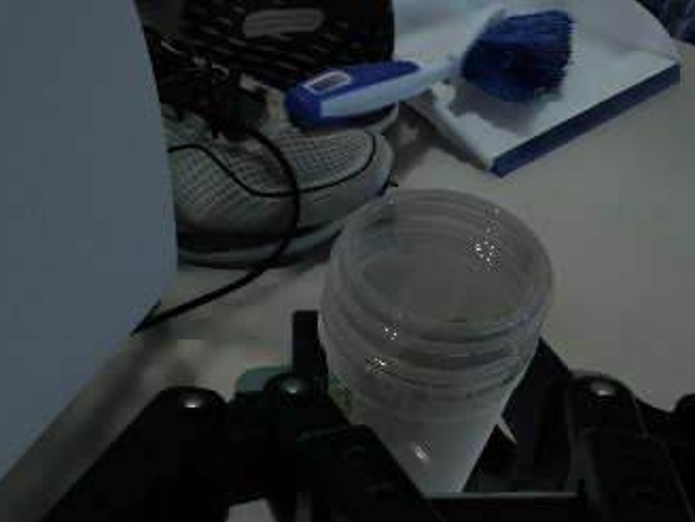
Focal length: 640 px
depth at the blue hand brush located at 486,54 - 44.7 cm
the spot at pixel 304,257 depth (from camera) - 35.2 cm
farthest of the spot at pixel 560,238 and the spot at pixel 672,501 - The spot at pixel 560,238
